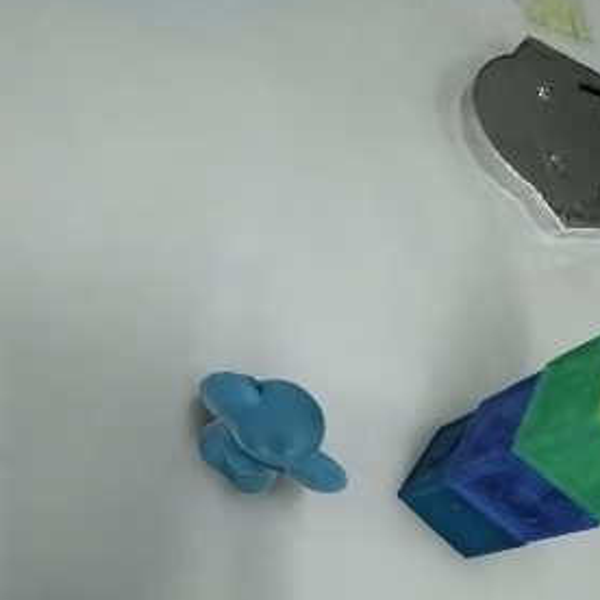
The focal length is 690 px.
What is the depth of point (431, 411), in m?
0.420
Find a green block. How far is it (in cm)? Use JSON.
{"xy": [583, 451], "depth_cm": 27.3}
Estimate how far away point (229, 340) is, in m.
0.388
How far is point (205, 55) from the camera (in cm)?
46.6
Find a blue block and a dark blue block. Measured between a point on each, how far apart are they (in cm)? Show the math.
Blue block: at (509, 503), depth ≈ 32.6 cm
Dark blue block: at (466, 520), depth ≈ 36.3 cm
Difference in the image plane ≈ 2.3 cm
Depth difference = 36.3 - 32.6 = 3.7 cm
Straight-line distance = sqrt(difference in the image plane^2 + depth difference^2) = sqrt(2.3^2 + 3.7^2) = 4.4 cm
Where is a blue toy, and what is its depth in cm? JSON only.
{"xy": [257, 435], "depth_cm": 28.7}
